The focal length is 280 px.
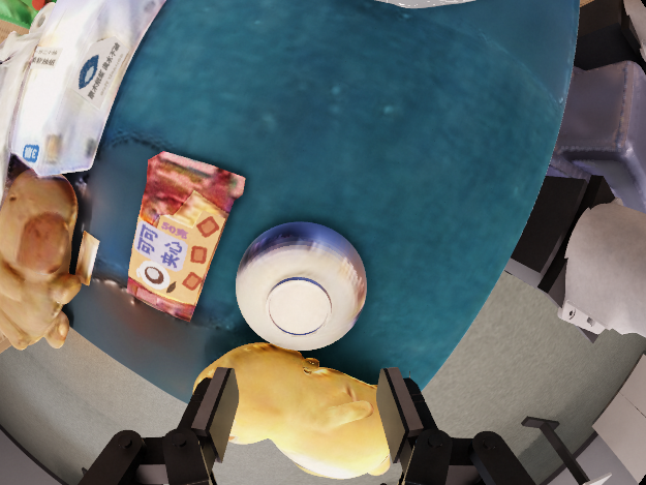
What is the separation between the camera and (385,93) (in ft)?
0.730

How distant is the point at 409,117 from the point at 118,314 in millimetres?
381

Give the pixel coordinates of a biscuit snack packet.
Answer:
(176, 273)

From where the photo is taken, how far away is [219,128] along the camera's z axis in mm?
226

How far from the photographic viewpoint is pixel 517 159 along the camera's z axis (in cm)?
23.8

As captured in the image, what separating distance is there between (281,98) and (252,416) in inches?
10.63

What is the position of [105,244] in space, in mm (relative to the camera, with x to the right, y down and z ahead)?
(-239, 3, 247)

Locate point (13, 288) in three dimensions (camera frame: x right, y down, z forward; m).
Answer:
(-0.309, 0.047, 0.157)

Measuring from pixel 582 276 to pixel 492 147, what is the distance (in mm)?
185

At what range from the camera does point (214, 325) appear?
0.271 m

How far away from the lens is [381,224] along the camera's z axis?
251 millimetres

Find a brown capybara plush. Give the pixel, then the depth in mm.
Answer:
(14, 281), 159 mm

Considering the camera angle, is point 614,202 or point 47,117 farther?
point 614,202

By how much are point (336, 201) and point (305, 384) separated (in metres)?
0.164

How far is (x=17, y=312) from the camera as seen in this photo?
6.55 inches

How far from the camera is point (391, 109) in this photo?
22.6 cm

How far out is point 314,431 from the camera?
7.60 inches

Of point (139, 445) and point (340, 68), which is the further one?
point (340, 68)

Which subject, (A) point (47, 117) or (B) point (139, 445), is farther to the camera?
(A) point (47, 117)
